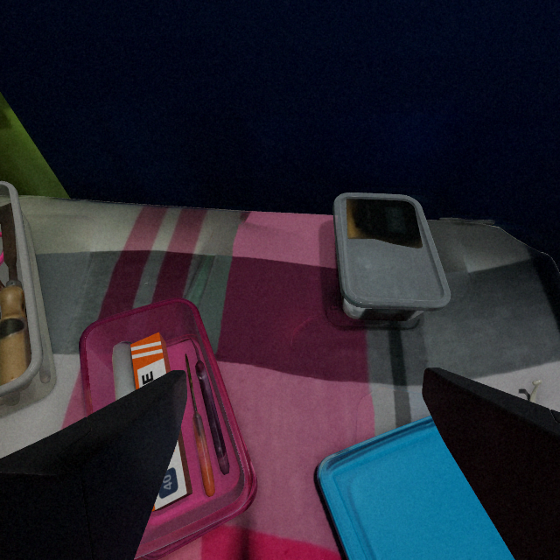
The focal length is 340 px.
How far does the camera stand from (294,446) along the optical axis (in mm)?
326

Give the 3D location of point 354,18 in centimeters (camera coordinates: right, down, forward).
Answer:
(7.0, -24.3, 31.4)

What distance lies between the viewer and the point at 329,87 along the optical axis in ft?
1.21

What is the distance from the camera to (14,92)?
38.0cm

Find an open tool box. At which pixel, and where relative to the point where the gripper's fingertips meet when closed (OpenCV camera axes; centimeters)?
(39, 369), offset (-23.3, 5.0, 20.7)

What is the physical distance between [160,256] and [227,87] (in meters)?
0.22

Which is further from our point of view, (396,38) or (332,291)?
(332,291)

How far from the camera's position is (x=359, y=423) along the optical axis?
0.34 m

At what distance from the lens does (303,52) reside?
33.9 centimetres

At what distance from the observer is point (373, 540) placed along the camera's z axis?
11.30 inches

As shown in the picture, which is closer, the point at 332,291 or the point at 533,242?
the point at 332,291

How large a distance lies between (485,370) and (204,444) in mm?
310

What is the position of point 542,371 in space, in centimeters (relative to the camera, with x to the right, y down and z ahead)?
(29.5, 10.3, 37.8)

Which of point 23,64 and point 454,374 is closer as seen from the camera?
point 454,374

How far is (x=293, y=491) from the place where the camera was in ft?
1.01

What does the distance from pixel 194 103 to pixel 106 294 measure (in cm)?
24.6

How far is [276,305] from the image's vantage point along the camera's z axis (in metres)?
0.41

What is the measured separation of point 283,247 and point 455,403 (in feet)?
1.22
